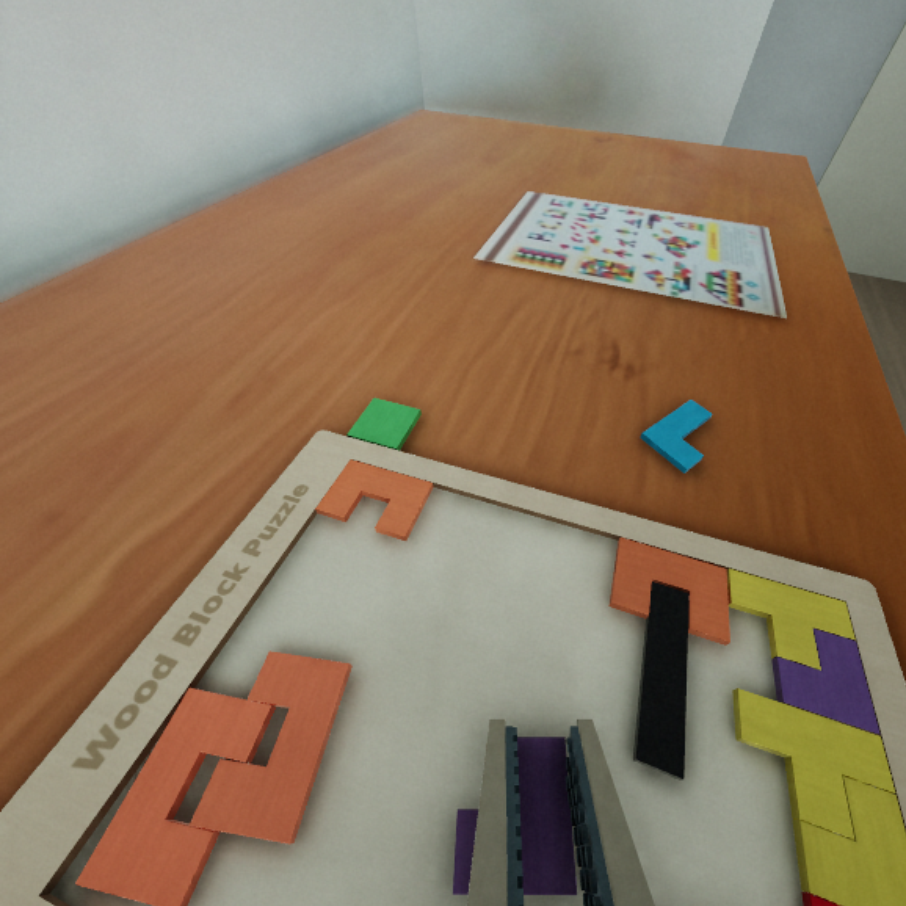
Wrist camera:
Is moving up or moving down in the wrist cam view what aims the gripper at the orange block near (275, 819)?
down
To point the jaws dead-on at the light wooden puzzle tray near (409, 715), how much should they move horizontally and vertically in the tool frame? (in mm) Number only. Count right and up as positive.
-42, -14
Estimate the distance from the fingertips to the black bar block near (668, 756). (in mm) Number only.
50
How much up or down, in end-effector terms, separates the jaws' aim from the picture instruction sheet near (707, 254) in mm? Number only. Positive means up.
+193
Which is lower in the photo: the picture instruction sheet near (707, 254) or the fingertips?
the fingertips
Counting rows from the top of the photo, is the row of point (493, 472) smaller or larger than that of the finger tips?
smaller
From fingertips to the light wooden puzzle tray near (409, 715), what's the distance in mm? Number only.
53
